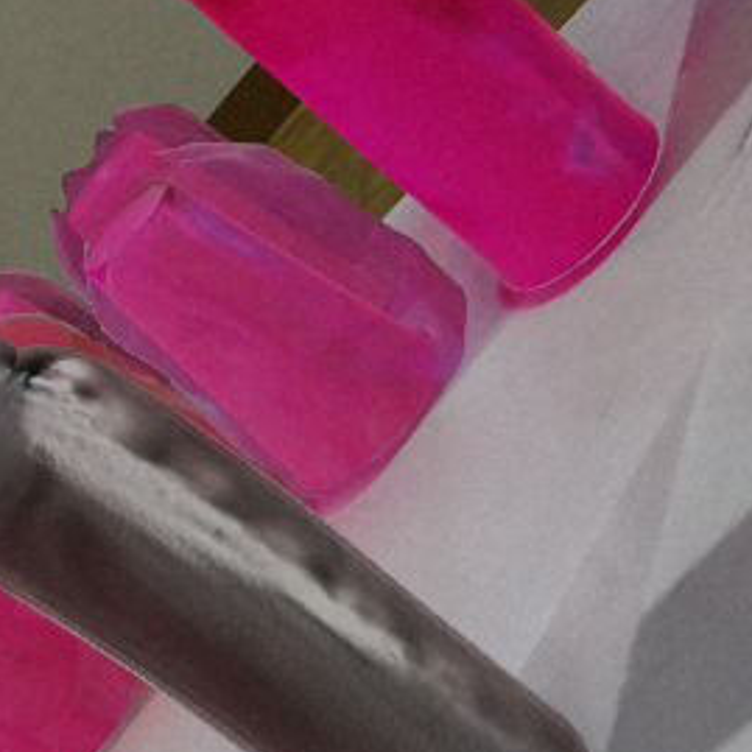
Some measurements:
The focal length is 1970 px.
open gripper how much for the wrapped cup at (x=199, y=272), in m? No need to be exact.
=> That'd be about 0.09 m.
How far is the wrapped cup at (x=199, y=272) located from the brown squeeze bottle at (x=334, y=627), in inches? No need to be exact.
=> Around 9 in, point to point.
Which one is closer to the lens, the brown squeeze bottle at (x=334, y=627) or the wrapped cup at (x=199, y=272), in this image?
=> Should be the brown squeeze bottle.
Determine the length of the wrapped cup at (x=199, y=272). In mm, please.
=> About 136 mm, I think.
